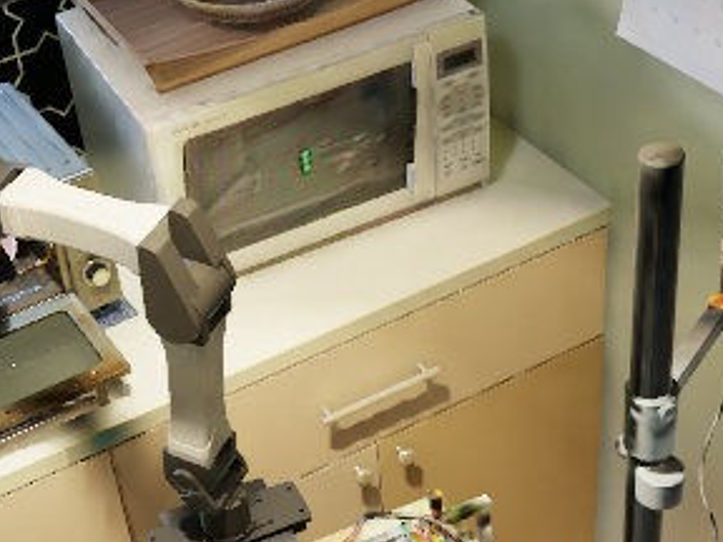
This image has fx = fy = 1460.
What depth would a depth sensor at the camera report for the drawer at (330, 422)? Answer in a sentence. In camera coordinates, the drawer at (330, 422) has a depth of 2.11 m.
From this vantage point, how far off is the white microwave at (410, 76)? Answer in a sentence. From where the picture was taken, the white microwave at (410, 76) is about 2.10 m away.
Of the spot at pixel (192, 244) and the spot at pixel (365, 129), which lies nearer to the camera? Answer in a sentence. Between the spot at pixel (192, 244) and the spot at pixel (365, 129), the lens is nearest to the spot at pixel (192, 244).
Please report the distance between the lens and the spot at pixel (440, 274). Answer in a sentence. From the look of it, the spot at pixel (440, 274) is 2.13 m from the camera.
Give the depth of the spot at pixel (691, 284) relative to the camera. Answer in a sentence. Along the camera's viewing axis, the spot at pixel (691, 284) is 2.13 m out.
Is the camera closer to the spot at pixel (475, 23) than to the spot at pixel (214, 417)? No
